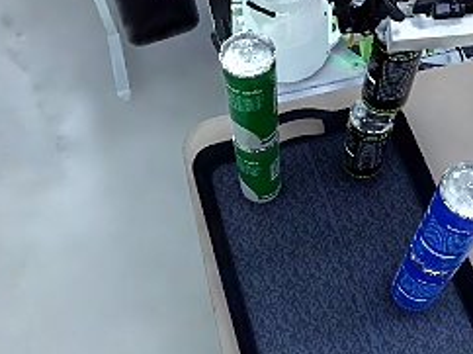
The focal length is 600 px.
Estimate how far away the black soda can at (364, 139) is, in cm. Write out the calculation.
Real span ≈ 4.9 cm
Edges: (346, 134), (386, 146)
Span in pixels = √((386 - 346)² + (146 - 134)²) = 42 px
Distance from the camera = focal length × real span / span in pixels = 600 × 4.9 / 42 = 70.0 cm
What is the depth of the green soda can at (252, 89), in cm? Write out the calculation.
Real span ≈ 5.0 cm
Edges: (225, 92), (277, 87)
Span in pixels = √((277 - 225)² + (92 - 87)²) = 52 px
Distance from the camera = focal length × real span / span in pixels = 600 × 5.0 / 52 = 57.7 cm
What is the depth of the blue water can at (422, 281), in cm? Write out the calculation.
Real span ≈ 4.9 cm
Edges: (397, 270), (441, 290)
Span in pixels = √((441 - 397)² + (290 - 270)²) = 48 px
Distance from the camera = focal length × real span / span in pixels = 600 × 4.9 / 48 = 61.2 cm
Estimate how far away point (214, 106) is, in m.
1.942
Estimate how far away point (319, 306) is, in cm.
72.6
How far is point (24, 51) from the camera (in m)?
2.109
